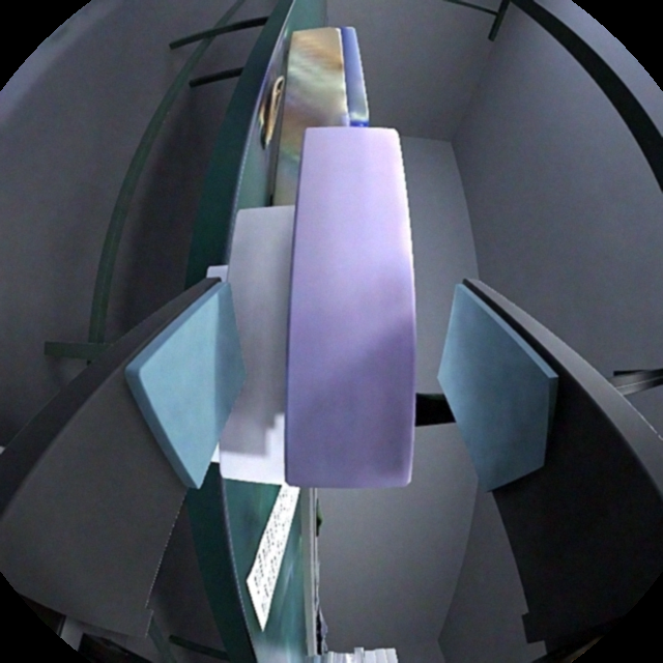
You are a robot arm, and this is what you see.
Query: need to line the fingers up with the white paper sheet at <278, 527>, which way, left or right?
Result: left
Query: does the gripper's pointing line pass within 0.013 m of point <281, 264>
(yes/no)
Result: No
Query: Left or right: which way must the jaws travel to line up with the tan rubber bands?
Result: left
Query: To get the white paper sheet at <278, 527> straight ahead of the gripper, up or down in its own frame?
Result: down
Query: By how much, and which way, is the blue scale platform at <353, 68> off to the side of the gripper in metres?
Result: right 0.016
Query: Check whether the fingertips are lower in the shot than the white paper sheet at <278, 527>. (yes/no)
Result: No
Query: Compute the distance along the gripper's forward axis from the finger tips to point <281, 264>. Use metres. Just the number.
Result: 0.036
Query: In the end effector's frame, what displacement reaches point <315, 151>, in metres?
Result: left 0.008, up 0.047, forward 0.026
